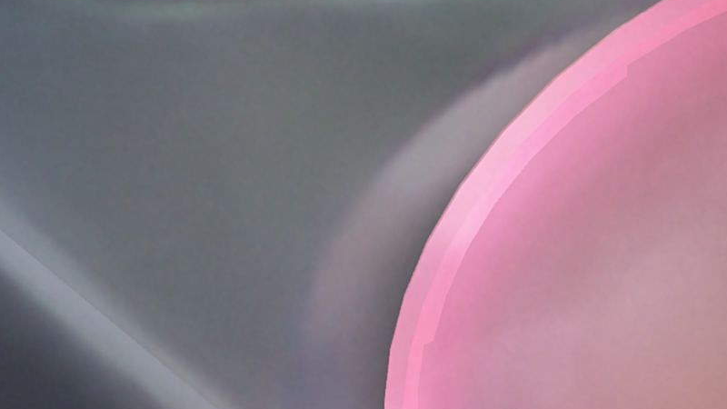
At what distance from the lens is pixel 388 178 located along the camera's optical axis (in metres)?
0.138

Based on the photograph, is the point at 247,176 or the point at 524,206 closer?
the point at 524,206

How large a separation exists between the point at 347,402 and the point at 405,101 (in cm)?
9.0

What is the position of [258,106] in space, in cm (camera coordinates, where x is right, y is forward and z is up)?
(-2.8, 13.6, 2.6)

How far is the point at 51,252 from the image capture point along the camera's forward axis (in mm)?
147

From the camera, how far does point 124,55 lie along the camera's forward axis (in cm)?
13.5

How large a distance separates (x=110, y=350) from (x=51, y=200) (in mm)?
46

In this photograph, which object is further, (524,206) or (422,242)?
(422,242)

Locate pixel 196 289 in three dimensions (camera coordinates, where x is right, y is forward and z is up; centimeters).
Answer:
(-4.9, 14.8, -2.5)

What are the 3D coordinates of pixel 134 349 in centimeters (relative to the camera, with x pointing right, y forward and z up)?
(-6.8, 14.8, -4.3)

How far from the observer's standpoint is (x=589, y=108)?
4.12 inches

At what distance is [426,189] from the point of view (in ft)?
0.454

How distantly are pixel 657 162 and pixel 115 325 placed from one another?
0.151 meters

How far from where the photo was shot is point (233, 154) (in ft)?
0.456

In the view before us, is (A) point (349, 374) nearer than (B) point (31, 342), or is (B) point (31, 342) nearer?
(B) point (31, 342)

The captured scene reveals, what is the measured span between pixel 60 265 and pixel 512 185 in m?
0.127

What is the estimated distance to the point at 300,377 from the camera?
0.153 meters

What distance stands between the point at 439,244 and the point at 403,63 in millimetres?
52

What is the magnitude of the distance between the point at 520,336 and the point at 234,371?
84 millimetres

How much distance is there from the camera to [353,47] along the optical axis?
0.431 feet

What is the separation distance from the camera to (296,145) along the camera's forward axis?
0.451 ft
